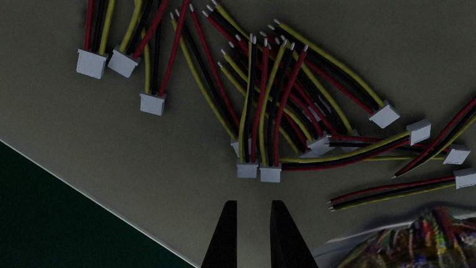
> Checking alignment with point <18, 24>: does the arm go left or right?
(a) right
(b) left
b
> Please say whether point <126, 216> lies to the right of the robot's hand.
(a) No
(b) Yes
a
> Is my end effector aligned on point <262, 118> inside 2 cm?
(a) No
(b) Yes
a
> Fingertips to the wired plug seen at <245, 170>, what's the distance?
1.3 cm
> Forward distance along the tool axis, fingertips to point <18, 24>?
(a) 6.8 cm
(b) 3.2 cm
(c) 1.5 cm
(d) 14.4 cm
c
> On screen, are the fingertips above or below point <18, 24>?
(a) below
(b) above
a
